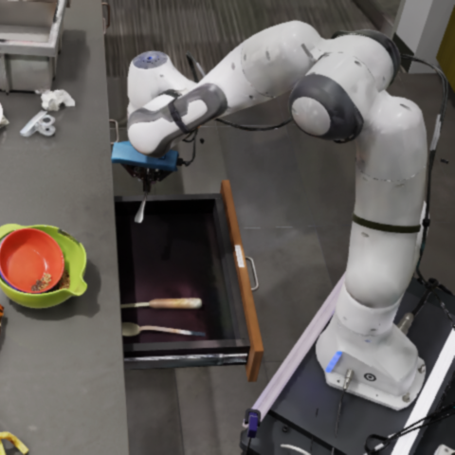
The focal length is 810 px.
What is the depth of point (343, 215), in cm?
315.4
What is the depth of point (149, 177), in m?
1.777
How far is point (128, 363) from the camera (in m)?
1.689
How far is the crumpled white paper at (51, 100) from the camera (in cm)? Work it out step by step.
Physical span ≈ 8.2 cm
Edges: (41, 103), (71, 97)
Span in the image = √((71 − 41)² + (103 − 97)²) = 31 px
Distance from the camera = focal length × physical span / span in the image = 810 × 8.2 / 31 = 214.3 cm
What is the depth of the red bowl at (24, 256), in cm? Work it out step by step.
Physical span ≈ 13.2 cm
Edges: (31, 228), (31, 292)
Span in the image = 292 − 228 = 64 px
Distance from the camera = focal length × physical span / span in the image = 810 × 13.2 / 64 = 167.1 cm
